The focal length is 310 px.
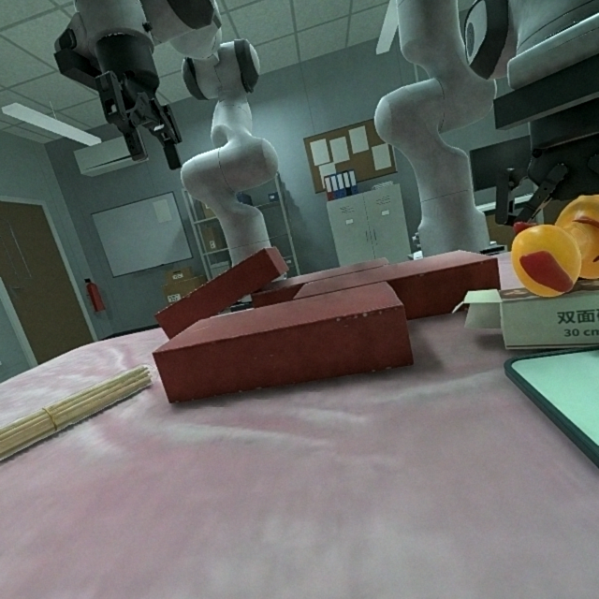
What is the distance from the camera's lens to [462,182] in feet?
2.173

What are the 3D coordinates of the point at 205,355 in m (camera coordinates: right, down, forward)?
(-0.086, 0.051, 0.279)

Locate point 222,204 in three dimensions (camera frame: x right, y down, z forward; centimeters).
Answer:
(-19.0, -23.4, 75.3)

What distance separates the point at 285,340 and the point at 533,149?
1.029 feet

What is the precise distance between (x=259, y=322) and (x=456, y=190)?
0.584 meters

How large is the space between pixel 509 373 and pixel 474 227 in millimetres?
579

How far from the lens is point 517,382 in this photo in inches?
7.63

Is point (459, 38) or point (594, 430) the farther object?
point (459, 38)

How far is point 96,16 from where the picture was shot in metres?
0.401

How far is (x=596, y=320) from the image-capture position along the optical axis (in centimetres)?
21.0

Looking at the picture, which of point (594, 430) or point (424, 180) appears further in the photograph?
point (424, 180)

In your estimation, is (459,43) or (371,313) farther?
(459,43)

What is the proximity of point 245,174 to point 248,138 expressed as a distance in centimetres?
8.6

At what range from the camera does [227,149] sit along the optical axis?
73.3 cm

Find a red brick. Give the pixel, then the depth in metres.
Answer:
[276, 331], 0.265 metres

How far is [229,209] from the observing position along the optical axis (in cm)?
75.4

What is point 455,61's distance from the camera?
1.993ft

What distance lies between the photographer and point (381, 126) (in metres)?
0.674
